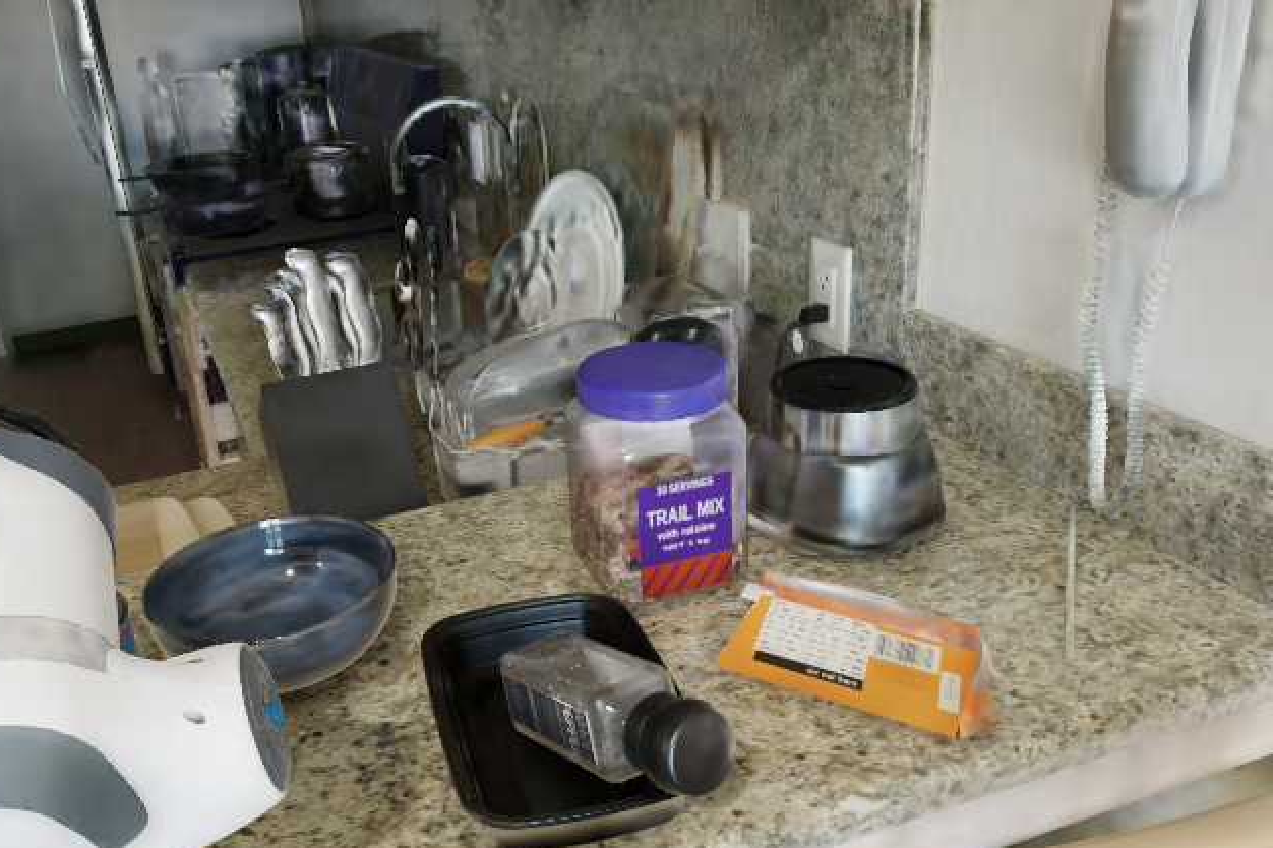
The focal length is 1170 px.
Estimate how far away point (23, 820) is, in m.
0.436
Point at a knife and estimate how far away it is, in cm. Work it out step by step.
Pixel: (318, 310)
Endpoints: (300, 250), (337, 369)
Size in the image = sqrt((337 - 300)**2 + (369 - 250)**2) = 125 px
True size ~ 12.7 cm
Distance = focal length * true size / size in the image = 1170 * 12.7 / 125 = 118.9 cm
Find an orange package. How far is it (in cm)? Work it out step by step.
Pixel: (834, 625)
Endpoints: (744, 614), (989, 687)
Size in the image = sqrt((989 - 744)**2 + (687 - 614)**2) = 256 px
True size ~ 16.4 cm
Distance = focal length * true size / size in the image = 1170 * 16.4 / 256 = 75.0 cm
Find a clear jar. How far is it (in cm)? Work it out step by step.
Pixel: (672, 537)
Endpoints: (569, 501), (747, 501)
Size in the image = 747 - 569 = 178 px
True size ~ 14.3 cm
Distance = focal length * true size / size in the image = 1170 * 14.3 / 178 = 94.0 cm
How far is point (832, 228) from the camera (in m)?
1.242
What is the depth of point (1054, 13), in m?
0.925
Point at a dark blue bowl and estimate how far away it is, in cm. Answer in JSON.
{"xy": [285, 607], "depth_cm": 93.1}
